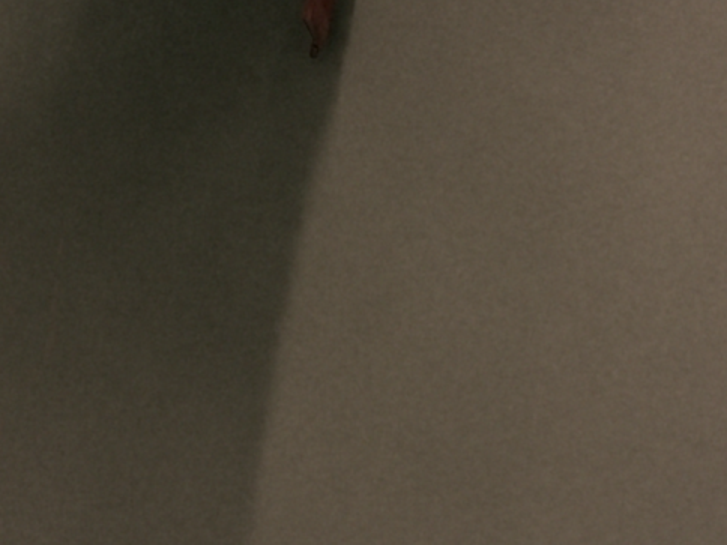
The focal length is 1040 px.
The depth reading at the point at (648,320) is 48.7 cm.
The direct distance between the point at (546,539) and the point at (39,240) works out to 34.2 cm.
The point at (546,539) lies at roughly 47.3 cm from the camera.
